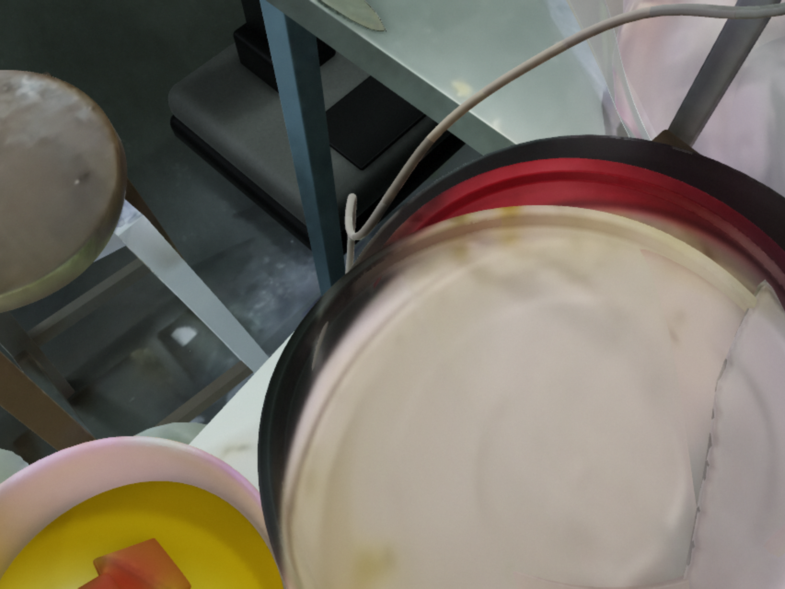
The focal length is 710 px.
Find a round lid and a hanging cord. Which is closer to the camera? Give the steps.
Round lid: at (560, 399), depth ≈ 30.3 cm
Hanging cord: at (771, 12), depth ≈ 23.3 cm
Compare the depths: 23.3 < 30.3
Closer to the camera: hanging cord
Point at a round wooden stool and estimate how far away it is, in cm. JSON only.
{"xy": [74, 169], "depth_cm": 70.8}
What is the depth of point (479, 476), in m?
0.29
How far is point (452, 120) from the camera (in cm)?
31.6
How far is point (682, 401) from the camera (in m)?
0.30
